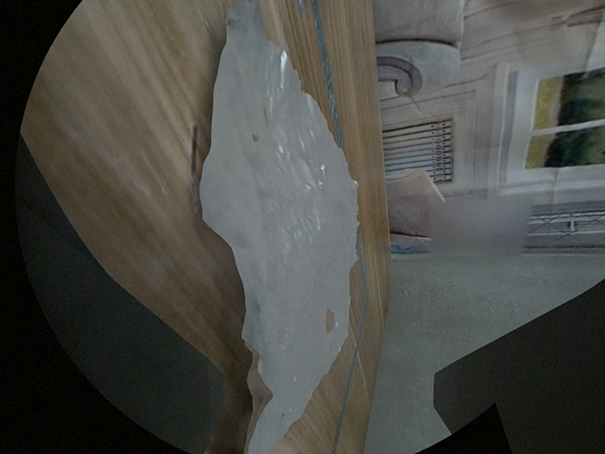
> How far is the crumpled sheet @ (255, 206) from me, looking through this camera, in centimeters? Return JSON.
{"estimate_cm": 16.3}
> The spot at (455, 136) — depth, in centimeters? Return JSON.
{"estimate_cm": 54.4}
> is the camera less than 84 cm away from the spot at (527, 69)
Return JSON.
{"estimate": true}
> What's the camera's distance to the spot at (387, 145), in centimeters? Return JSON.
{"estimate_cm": 59.3}
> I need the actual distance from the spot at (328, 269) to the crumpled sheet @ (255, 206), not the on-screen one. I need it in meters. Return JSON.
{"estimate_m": 0.110}
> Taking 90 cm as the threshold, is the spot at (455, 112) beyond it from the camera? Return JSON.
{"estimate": false}
